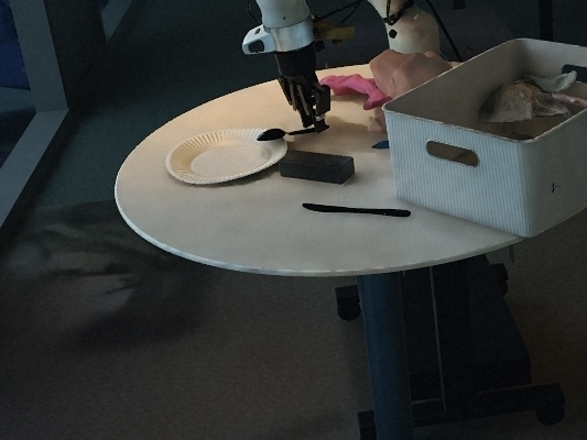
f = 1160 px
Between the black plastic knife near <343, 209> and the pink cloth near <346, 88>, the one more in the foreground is the black plastic knife.
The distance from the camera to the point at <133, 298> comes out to thirteen feet.
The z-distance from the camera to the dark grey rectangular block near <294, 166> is seven feet.
